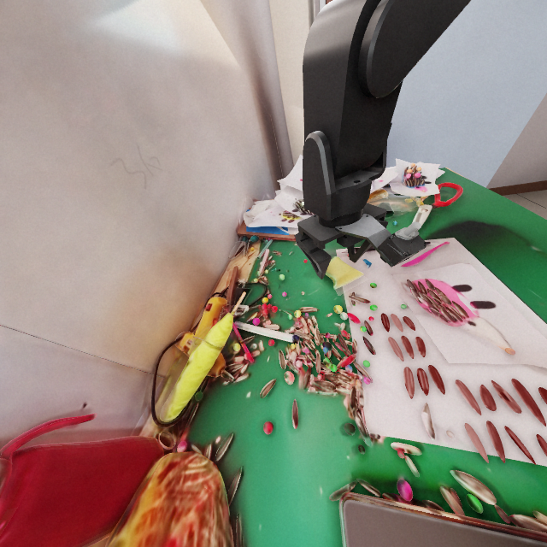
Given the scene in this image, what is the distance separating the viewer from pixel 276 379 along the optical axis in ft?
0.703

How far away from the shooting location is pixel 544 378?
15.9cm

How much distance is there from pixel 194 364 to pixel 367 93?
12.29 inches

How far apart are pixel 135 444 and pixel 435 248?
1.691 ft

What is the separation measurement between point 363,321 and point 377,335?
0.024 metres

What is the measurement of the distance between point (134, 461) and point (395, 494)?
0.805 ft

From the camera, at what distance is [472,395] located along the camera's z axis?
0.160 meters

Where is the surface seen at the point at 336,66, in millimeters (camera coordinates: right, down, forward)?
(44, -145, 111)

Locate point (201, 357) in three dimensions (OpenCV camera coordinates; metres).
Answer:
(-0.093, 0.109, 0.206)

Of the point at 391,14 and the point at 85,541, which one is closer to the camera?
the point at 391,14

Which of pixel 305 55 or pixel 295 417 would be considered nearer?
pixel 305 55

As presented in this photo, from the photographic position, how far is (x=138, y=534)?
0.127 m

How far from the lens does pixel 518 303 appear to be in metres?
0.207

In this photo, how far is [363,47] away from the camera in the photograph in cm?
9.8

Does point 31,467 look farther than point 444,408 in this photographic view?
No

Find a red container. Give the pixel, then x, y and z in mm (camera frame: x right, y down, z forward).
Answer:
[91,477], at (-150, 168, 131)

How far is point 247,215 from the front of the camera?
50.5cm

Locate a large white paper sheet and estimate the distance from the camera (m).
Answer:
[387, 404], 0.174 m

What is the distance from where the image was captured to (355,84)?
0.371 ft
